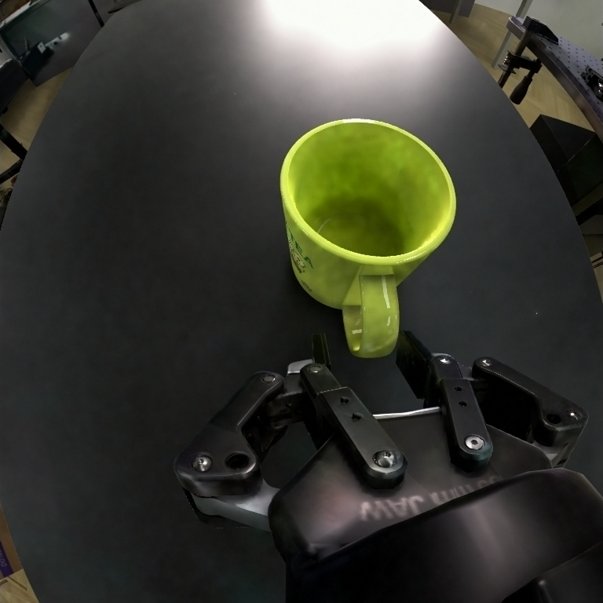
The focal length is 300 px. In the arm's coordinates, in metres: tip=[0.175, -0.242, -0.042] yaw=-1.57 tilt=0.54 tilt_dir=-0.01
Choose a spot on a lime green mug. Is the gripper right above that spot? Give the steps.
Lime green mug: at (389, 188)
Going straight down, the gripper lands at: (357, 348)
Error right in the picture ≈ 0.027 m
Error up in the picture ≈ 0.099 m
Picture right, in the arm's axes = (cos(yaw), sin(yaw)) = (cos(-1.57), sin(-1.57)) = (0.001, -1.000)
Picture up, in the arm's axes = (-sin(yaw), cos(yaw)) = (1.000, 0.001)
Move = error right * picture right + error up * picture up = 0.027 * (0.001, -1.000) + 0.099 * (1.000, 0.001) = (0.099, -0.027) m
Target = tip + move = (0.175, -0.242) + (0.099, -0.027) = (0.274, -0.269) m
Distance to move = sqrt(0.099^2 + (-0.027)^2) = 0.103 m
Lined up (within 0.02 m)? 0.103 >= 0.02, so no
